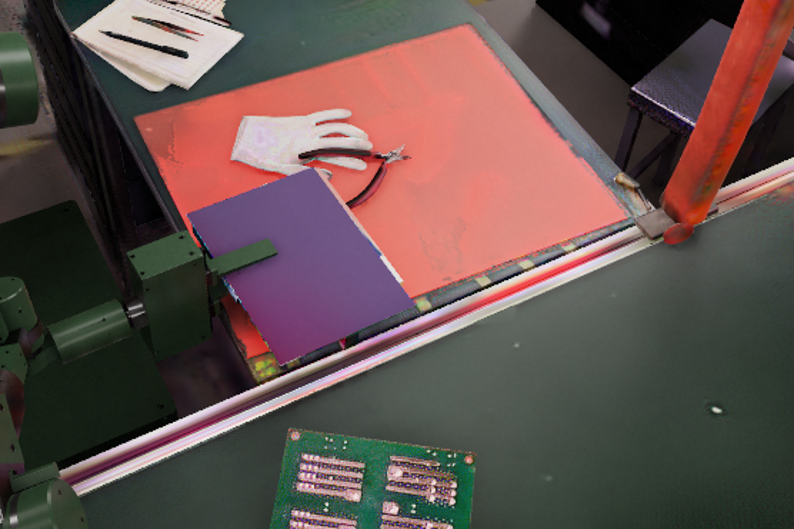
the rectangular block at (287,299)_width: 0.2m
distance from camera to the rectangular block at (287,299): 1.2m
